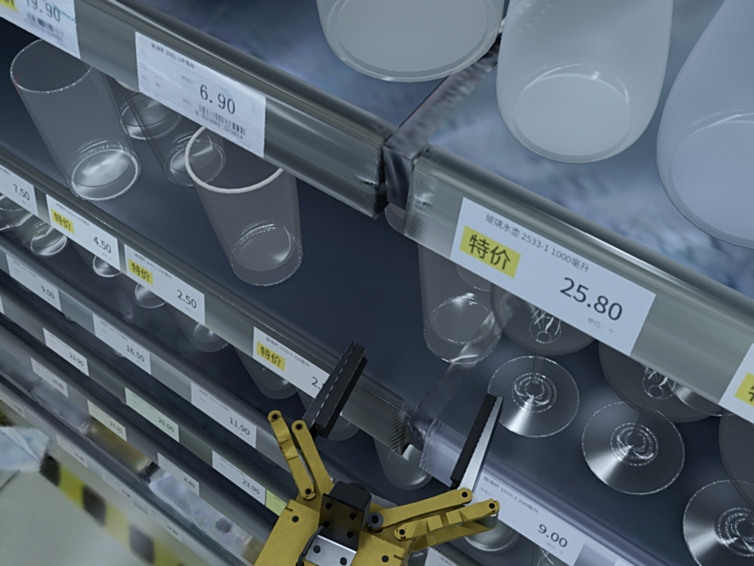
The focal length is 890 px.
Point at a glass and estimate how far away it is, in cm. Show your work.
Position in the image: (59, 90)
Edges: (42, 137), (115, 98)
Size in the image = √((115 − 42)² + (137 − 98)²) = 83 px
Real size ≈ 6.9 cm
Depth = focal length × real size / size in the image = 890 × 6.9 / 83 = 74.0 cm
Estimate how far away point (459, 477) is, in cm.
58.1
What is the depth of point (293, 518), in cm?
56.0
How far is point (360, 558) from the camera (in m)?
0.544
